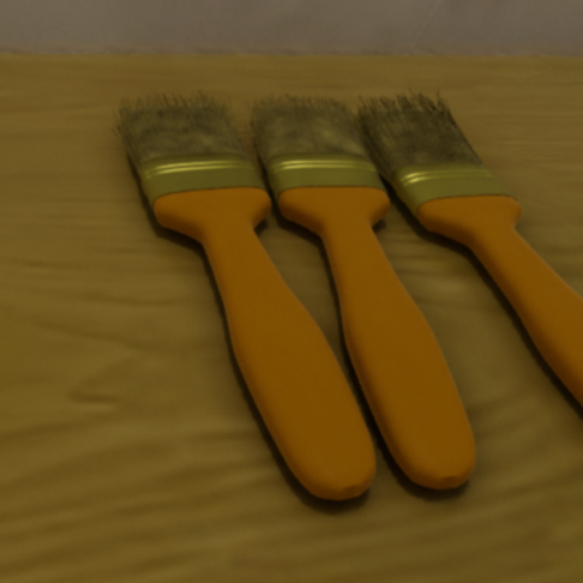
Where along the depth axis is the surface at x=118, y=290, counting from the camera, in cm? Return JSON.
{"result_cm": 21.5}
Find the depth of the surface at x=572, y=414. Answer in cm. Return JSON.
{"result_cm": 19.0}
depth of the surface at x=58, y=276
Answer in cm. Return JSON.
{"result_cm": 21.8}
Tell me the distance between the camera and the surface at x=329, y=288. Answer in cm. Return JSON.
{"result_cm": 22.4}
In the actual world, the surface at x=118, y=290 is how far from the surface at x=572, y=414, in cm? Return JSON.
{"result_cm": 12.3}
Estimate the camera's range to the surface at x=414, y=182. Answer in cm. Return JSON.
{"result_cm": 25.9}
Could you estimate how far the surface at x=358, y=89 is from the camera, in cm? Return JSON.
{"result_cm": 35.2}
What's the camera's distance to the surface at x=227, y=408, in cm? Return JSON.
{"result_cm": 18.2}
